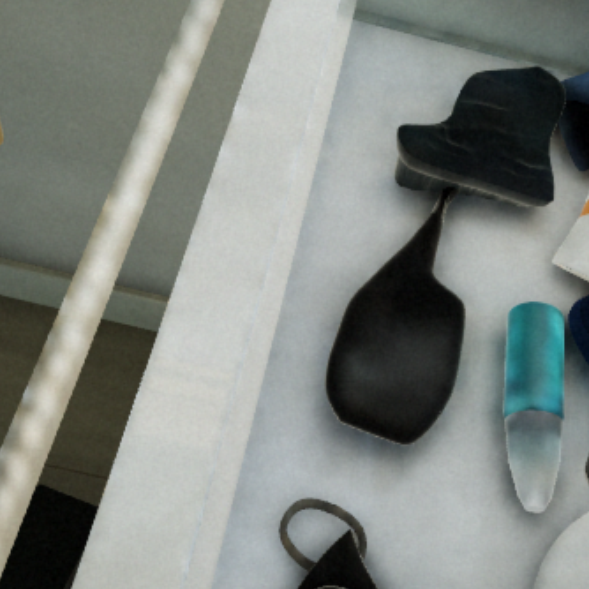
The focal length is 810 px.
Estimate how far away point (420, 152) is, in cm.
39.7
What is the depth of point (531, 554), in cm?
34.2
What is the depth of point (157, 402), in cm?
15.5
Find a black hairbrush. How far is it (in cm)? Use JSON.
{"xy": [406, 346], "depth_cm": 35.6}
